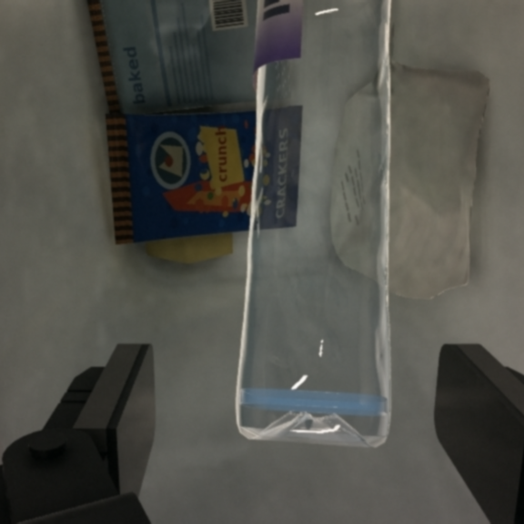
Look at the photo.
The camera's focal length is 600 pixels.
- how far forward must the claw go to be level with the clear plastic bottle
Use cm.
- around 10.8 cm
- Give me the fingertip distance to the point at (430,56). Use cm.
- around 19.3 cm
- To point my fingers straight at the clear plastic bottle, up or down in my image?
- up
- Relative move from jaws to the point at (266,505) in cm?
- left 0.2 cm, then down 8.2 cm, then forward 7.2 cm
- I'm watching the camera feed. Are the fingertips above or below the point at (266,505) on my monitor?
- above
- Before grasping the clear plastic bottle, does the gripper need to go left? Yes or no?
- no
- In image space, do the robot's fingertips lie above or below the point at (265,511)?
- above
